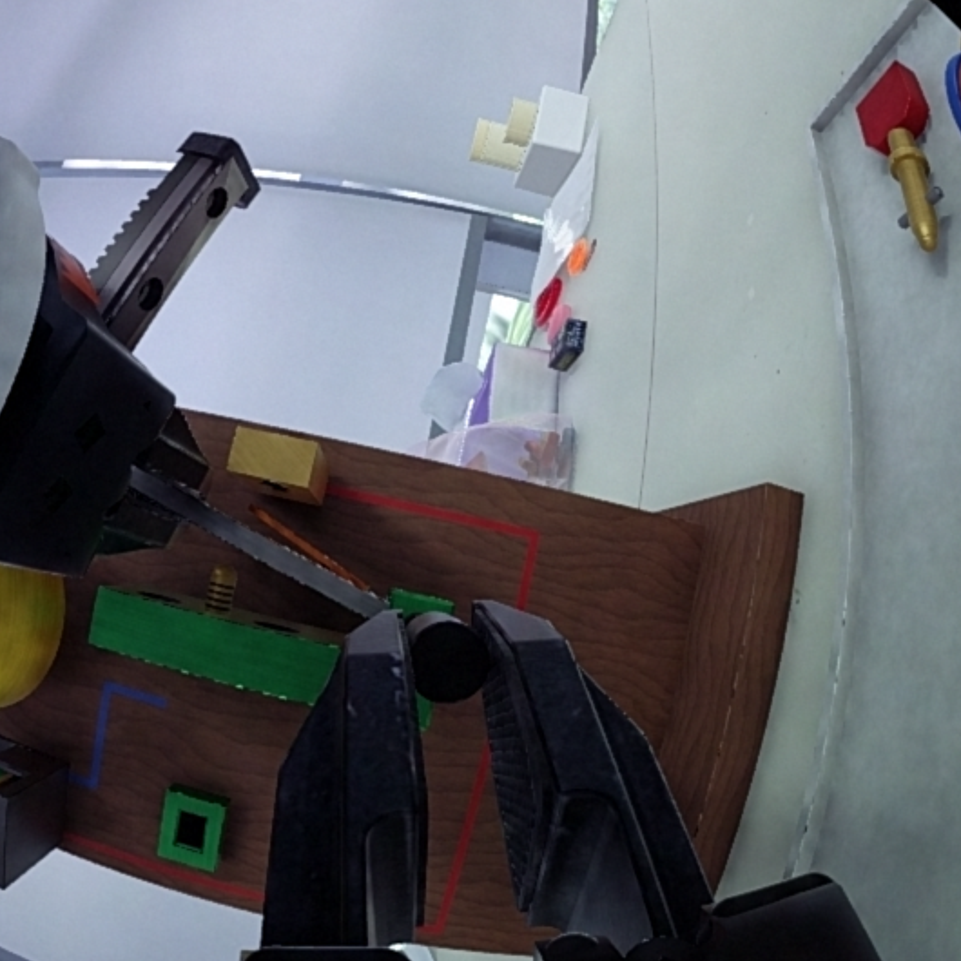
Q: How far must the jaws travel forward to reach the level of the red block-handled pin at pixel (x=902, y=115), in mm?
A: 44
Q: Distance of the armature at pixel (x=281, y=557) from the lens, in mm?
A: 160
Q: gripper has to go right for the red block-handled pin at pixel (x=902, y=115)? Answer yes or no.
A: Yes
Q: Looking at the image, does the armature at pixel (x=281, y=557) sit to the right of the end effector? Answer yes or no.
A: No
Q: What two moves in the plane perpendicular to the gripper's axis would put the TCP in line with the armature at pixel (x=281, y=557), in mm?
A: left 35; down 16
